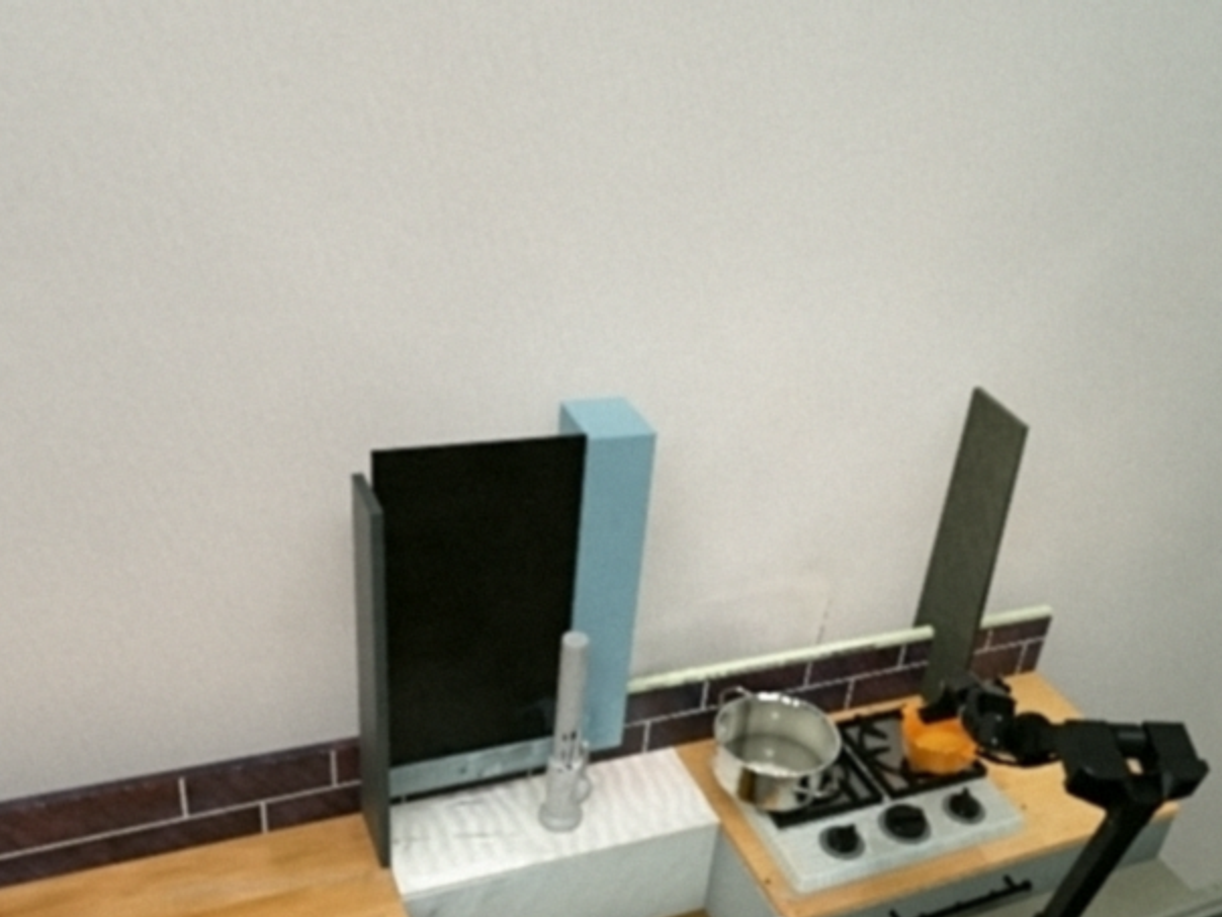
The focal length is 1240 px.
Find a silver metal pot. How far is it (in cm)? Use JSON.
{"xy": [790, 749], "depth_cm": 144.4}
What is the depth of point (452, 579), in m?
1.183
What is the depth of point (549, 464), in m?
1.165
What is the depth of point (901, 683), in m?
1.618
